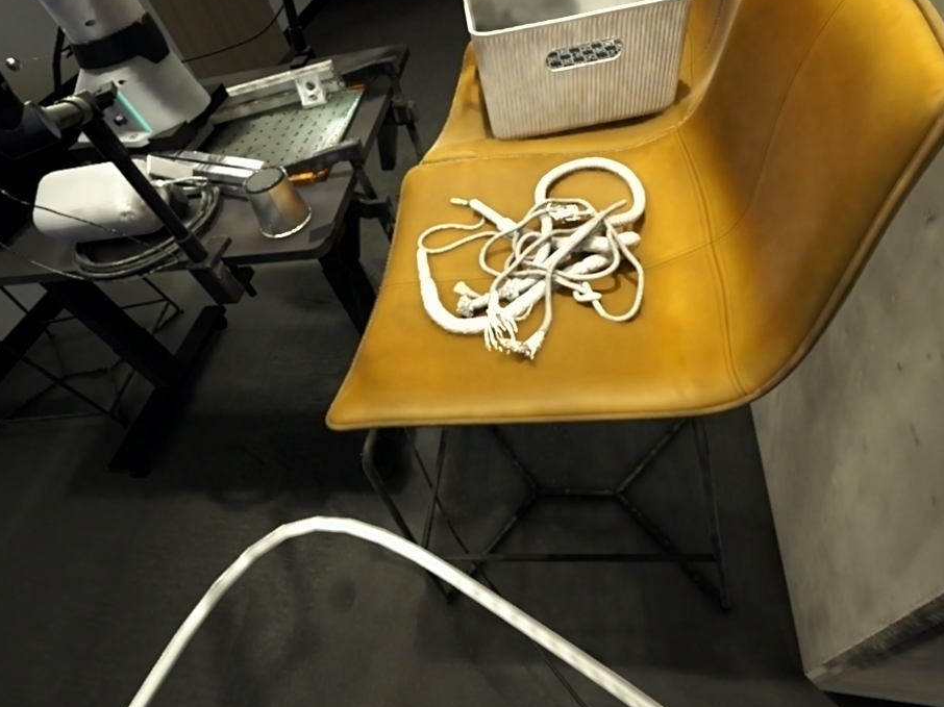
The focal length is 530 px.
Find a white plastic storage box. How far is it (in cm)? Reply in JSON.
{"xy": [507, 32], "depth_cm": 67.3}
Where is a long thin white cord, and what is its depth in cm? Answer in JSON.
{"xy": [556, 277], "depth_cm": 59.9}
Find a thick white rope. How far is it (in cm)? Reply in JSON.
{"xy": [426, 281], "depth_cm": 64.7}
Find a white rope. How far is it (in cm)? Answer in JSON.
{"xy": [555, 173], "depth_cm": 71.3}
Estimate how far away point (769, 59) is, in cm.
48.3
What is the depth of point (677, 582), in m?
1.016
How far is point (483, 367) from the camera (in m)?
0.549
